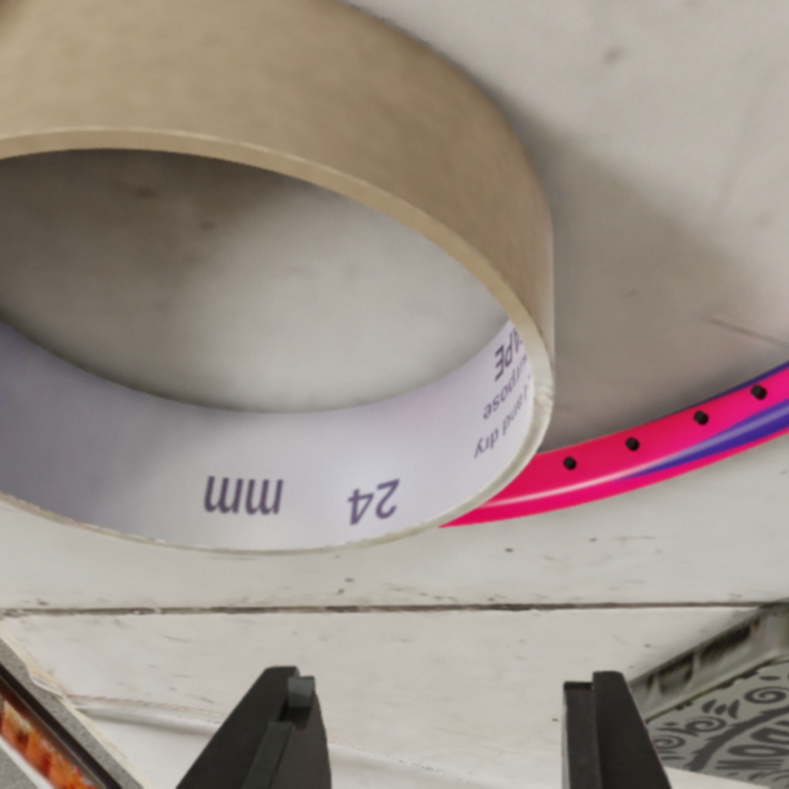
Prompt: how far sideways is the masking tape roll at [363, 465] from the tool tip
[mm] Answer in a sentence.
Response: With respect to the gripper tips, the lateral displacement of the masking tape roll is 17 mm left.

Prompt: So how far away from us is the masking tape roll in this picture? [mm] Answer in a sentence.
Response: The depth of the masking tape roll is 170 mm.

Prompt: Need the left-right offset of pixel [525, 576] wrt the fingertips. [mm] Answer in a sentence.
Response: Taken left-right from the claw, pixel [525, 576] is located 7 mm right.

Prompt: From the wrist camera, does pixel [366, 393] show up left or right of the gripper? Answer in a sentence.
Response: With respect to the fingers, pixel [366, 393] is located on the left.

